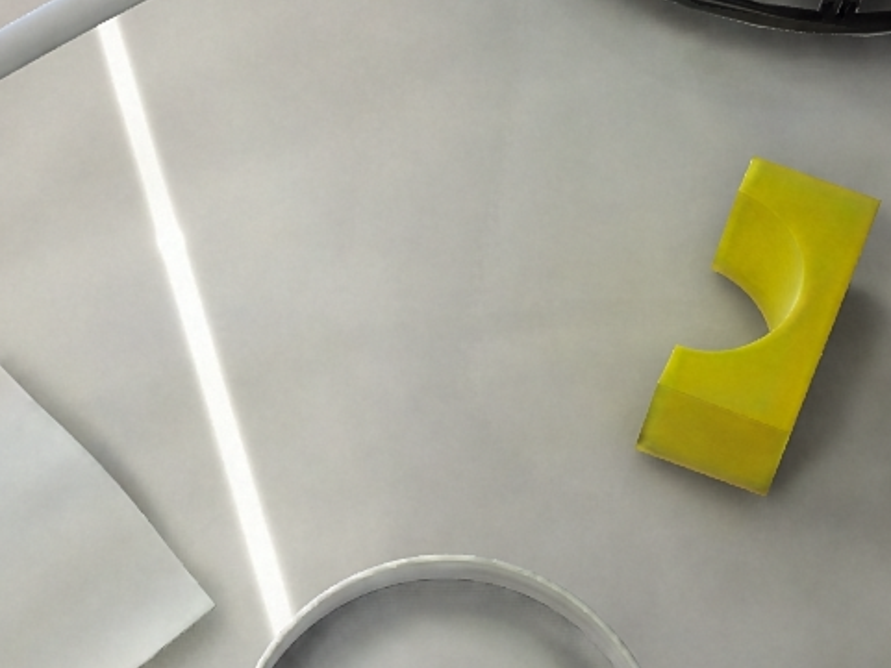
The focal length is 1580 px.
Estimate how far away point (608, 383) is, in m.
0.363
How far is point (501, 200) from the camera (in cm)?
38.1
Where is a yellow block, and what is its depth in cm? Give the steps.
Pixel: (790, 239)
Opposite edges: (699, 471), (814, 177)
Apparent span = sqrt((814 - 699)^2 + (471 - 177)^2) = 316 px
Physical span: about 6.8 cm
Depth = focal length * physical span / apparent span = 1580 * 6.8 / 316 = 34.0 cm
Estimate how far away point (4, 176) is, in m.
0.387
